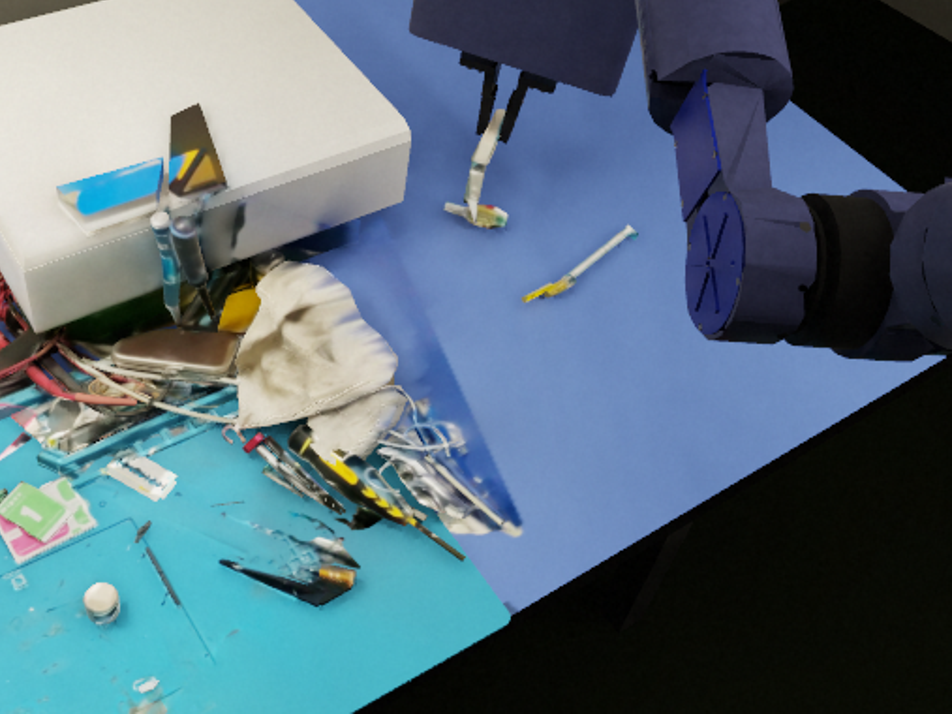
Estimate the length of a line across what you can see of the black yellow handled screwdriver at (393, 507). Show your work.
Actual span ≈ 12.9 cm
Edges: (292, 432), (463, 560)
Span in pixels = √((463 - 292)² + (560 - 432)²) = 214 px
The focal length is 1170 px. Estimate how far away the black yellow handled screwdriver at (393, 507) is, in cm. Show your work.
Distance = focal length · actual span / span in pixels = 1170 · 12.9 / 214 = 70.5 cm
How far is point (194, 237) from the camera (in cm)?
68.0
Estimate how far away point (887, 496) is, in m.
1.679
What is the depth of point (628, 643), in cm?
149.2
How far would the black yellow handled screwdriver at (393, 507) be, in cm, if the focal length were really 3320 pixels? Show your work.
Distance = focal length · actual span / span in pixels = 3320 · 12.9 / 214 = 200.1 cm
